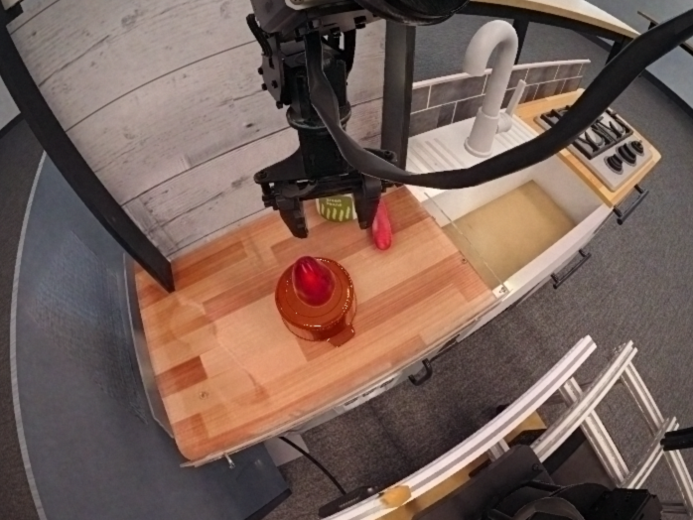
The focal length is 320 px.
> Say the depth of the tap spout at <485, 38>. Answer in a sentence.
The tap spout at <485, 38> sits 0.259 metres from the camera.
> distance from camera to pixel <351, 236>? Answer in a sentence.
From the lens, pixel <351, 236> is about 0.383 metres away.
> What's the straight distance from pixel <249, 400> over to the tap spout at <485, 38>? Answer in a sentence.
As the crow flies, pixel <249, 400> to the tap spout at <485, 38> is 0.454 metres.
